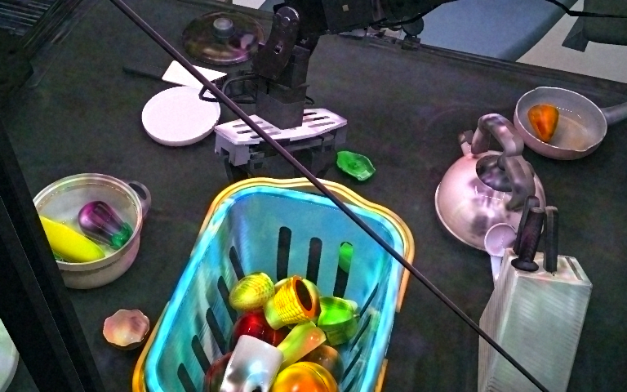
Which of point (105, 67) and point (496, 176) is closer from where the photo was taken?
point (496, 176)

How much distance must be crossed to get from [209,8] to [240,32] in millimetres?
91

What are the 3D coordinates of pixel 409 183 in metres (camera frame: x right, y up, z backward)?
(0.115, 0.015, -0.891)

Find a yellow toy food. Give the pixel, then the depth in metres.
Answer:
[244,291], 0.705 metres

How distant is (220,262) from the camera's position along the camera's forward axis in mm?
687

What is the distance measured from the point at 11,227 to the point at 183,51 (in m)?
0.815

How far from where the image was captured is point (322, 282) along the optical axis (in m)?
0.756

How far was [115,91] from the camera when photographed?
0.975 metres

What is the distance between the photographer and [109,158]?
896 millimetres

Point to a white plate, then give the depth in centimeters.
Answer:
(197, 117), 94.6 centimeters

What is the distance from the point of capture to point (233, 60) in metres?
1.014

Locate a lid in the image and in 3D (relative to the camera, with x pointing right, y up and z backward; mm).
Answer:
(239, 46), at (-102, 208, -1026)

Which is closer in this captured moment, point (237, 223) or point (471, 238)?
point (237, 223)

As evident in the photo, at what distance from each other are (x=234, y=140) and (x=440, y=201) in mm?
255

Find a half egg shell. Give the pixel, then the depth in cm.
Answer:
(123, 336), 73.6 cm

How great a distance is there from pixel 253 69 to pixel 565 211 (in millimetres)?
408

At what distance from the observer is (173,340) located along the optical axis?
609 millimetres

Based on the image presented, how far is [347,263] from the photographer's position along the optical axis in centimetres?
80.0

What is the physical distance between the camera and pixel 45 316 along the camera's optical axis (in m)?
0.290

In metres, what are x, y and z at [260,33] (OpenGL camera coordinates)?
(-0.075, 0.230, -1.051)

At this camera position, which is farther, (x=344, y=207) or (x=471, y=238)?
(x=471, y=238)
